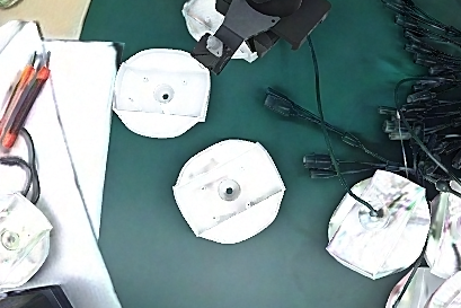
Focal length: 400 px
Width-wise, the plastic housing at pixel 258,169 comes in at 11.3 cm.
